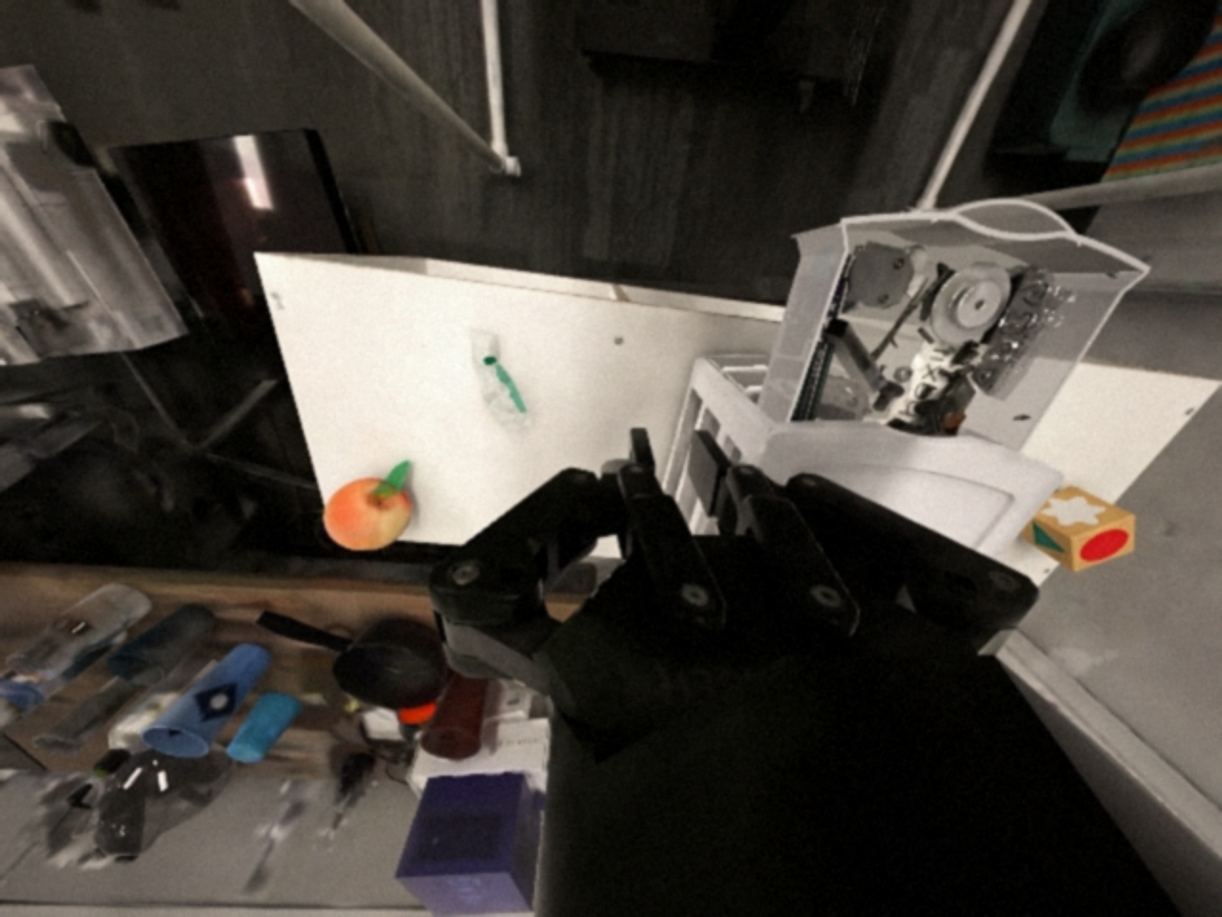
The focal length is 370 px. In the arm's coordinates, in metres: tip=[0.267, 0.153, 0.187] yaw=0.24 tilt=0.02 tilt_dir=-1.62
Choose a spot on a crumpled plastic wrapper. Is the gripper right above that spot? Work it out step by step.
Crumpled plastic wrapper: pixel (501, 390)
Spot straight below the gripper: (633, 353)
Offset right in the picture ≈ -0.122 m
Offset up in the picture ≈ -0.034 m
Picture right, in the arm's axes = (cos(yaw), sin(yaw)) = (cos(0.24), sin(0.24)) = (0.971, 0.238)
Picture up, in the arm's axes = (-sin(yaw), cos(yaw)) = (-0.238, 0.971)
Move = offset right · picture right + offset up · picture up = -0.122 · (0.971, 0.238) + (-0.034) · (-0.238, 0.971) = (-0.110, -0.062) m
New position = tip + move = (0.267, 0.153) + (-0.110, -0.062) = (0.157, 0.091) m
Distance to move = √((-0.110)² + (-0.062)²) = 0.126 m
Lined up (within 0.02 m)? 0.126 ≥ 0.02, so no
